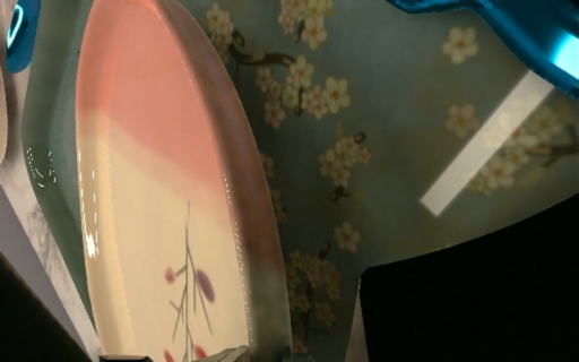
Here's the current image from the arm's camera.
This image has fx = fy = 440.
Q: If I'm looking through this camera, how far away is point (85,3) in mm?
A: About 240 mm.
Q: How far is point (308,304) from me, looking through this camera in mm?
A: 168 mm or so.
Q: Depth check: is point (394,83) in front of point (256,242) from the camera's point of view? Return a boolean.
A: false
Q: What's the 3D distance point (256,335) to point (438,189) in mm?
A: 64 mm
Q: If you measured from the camera, would point (256,335) or point (438,189) be closer?
A: Point (256,335) is nearer.
